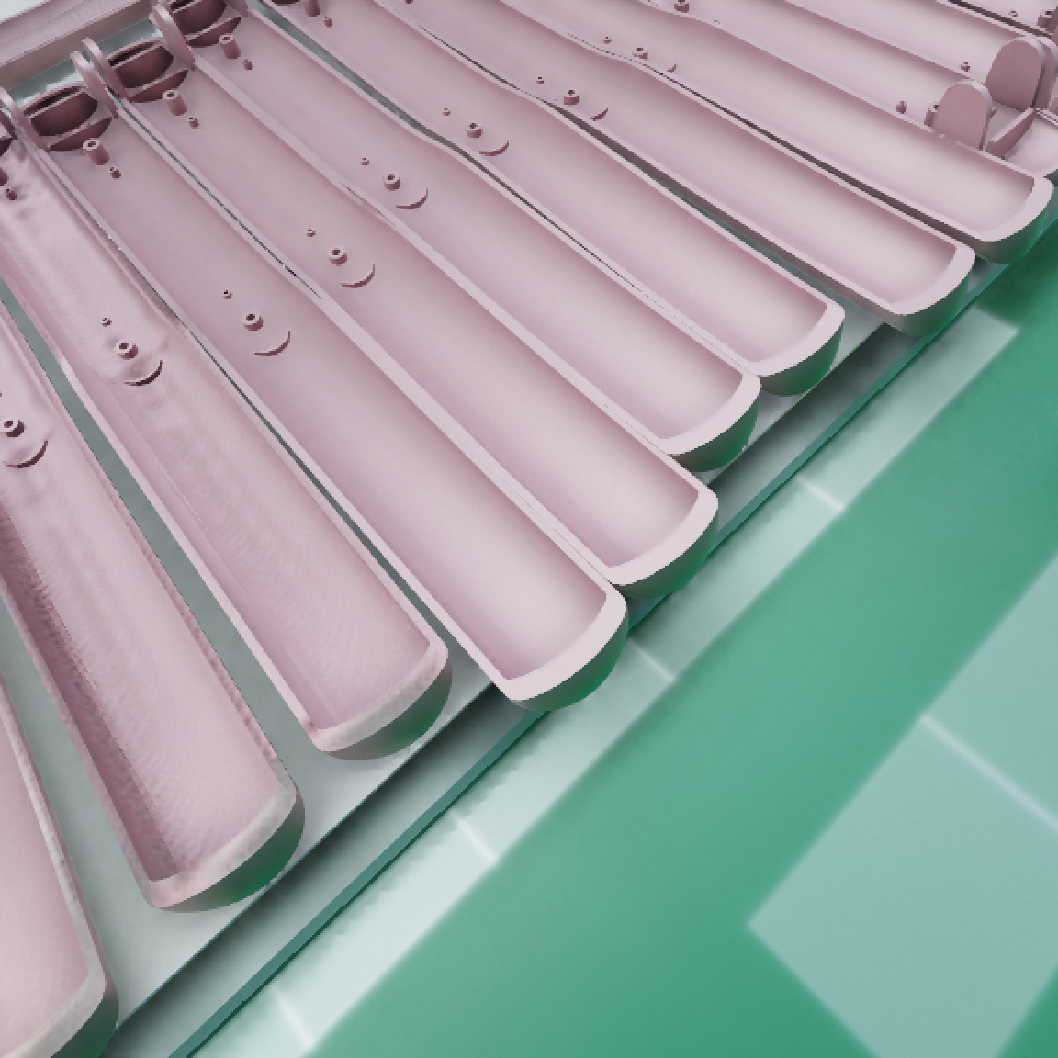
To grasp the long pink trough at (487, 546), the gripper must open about 3.0 cm.
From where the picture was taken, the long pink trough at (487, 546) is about 17.3 cm away.
